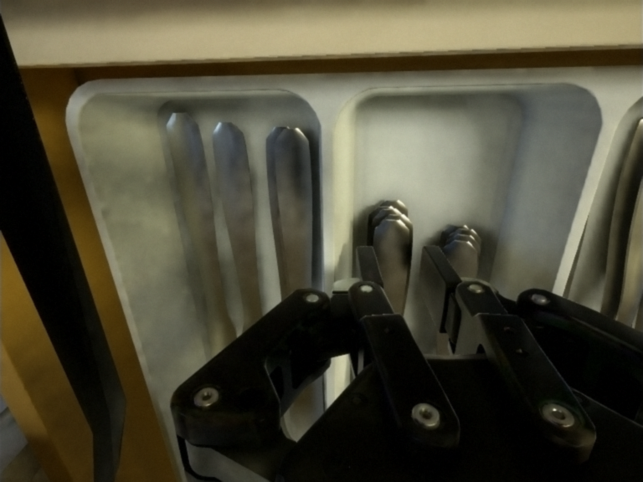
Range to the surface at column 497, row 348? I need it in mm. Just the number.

90

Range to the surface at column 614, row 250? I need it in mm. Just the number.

180

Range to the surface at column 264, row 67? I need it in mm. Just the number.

172

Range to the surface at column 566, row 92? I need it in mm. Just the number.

128

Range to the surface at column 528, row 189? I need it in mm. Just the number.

165

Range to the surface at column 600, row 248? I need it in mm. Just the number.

189

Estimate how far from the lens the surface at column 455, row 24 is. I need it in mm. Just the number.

85

